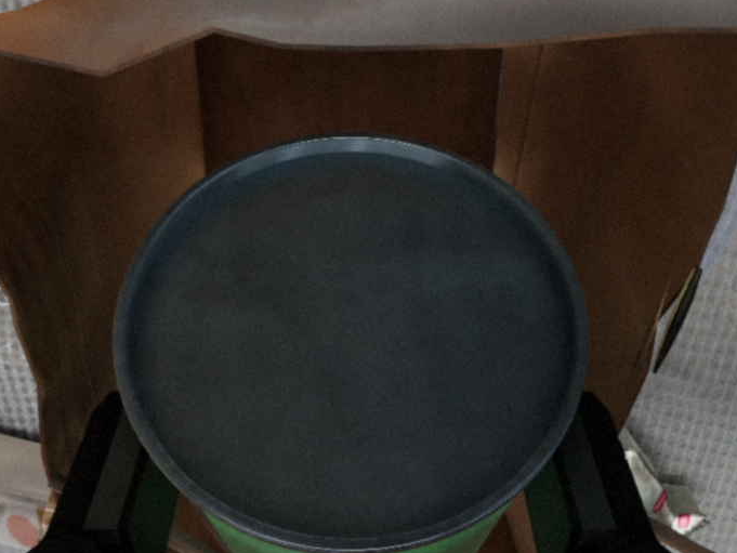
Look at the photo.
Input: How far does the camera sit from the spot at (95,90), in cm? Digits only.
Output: 19.9
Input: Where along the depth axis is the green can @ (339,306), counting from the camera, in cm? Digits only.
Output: 10.7
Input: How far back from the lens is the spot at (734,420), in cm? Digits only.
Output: 49.9
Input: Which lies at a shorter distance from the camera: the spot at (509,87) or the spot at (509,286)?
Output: spot at (509,286)
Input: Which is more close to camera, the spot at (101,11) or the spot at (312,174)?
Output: spot at (312,174)
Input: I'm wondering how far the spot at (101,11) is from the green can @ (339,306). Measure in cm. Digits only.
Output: 10.2
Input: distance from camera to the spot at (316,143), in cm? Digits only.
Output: 12.1
